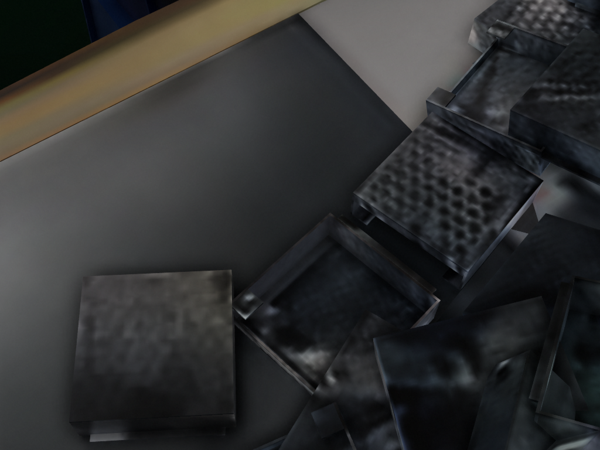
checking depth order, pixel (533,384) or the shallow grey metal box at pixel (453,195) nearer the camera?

Pixel (533,384) is closest.

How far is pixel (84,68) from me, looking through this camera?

Roughly 0.277 metres.

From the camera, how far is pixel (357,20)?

I'd estimate 0.293 metres.

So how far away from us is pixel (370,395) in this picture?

I'd estimate 0.196 metres.

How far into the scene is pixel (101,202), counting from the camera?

0.248 metres.

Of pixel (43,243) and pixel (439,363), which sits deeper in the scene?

Pixel (43,243) is the more distant one.

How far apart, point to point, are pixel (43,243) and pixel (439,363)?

0.129 metres

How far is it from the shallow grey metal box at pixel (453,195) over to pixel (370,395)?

0.072 metres

